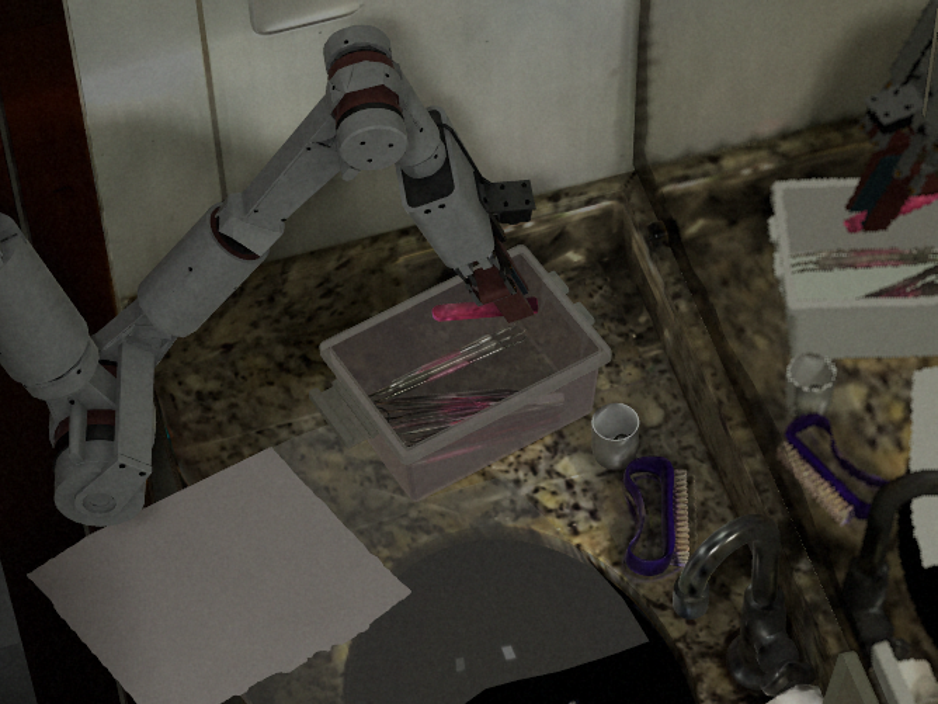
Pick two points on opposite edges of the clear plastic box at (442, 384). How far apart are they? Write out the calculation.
True size ≈ 22.6 cm
Opposite edges: (338, 438), (586, 310)
Apparent size = √((586 - 338)² + (438 - 310)²) = 279 px
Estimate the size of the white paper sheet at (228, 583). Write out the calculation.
True size ≈ 22.0 cm
Opposite edges: (92, 652), (343, 525)
Apparent size = √((343 - 92)² + (652 - 525)²) = 281 px
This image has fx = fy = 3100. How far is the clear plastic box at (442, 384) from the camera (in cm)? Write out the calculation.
Depth = focal length · true size / apparent size = 3100 · 22.6 / 279 = 251.1 cm
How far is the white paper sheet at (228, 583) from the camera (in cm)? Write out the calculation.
Depth = focal length · true size / apparent size = 3100 · 22.0 / 281 = 242.7 cm
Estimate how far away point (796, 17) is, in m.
1.985
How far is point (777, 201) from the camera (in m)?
2.131
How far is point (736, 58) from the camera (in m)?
2.143
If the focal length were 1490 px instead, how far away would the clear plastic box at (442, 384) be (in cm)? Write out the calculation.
Depth = focal length · true size / apparent size = 1490 · 22.6 / 279 = 120.7 cm
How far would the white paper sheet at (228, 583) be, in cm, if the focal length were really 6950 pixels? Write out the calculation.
Depth = focal length · true size / apparent size = 6950 · 22.0 / 281 = 544.1 cm
